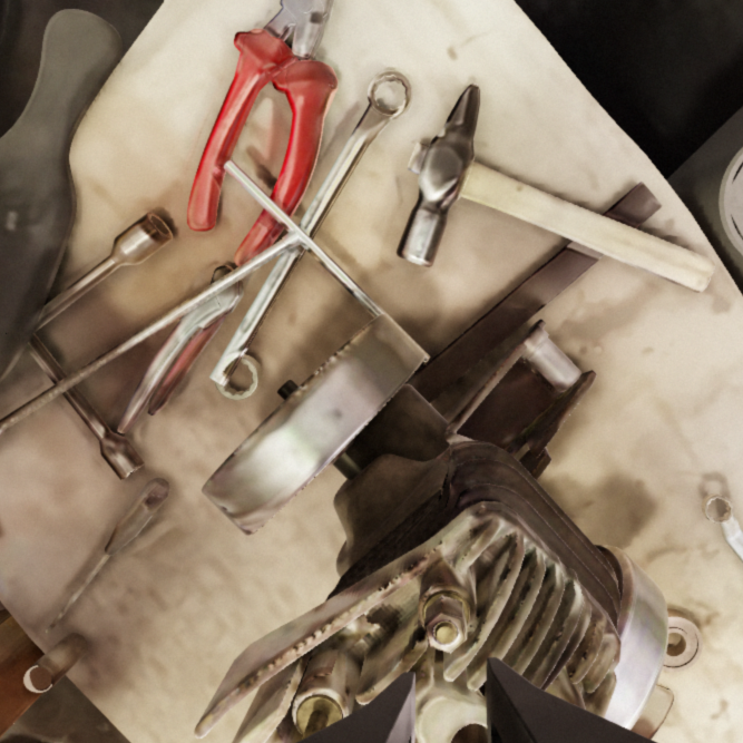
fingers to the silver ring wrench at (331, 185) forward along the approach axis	23.0 centimetres
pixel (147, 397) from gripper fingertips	30.6 centimetres
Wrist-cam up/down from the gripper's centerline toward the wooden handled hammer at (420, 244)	up
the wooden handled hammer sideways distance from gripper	1.6 centimetres left
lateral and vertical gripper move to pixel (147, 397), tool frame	18.3 centimetres left / 2.9 centimetres up
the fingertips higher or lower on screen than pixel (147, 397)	lower
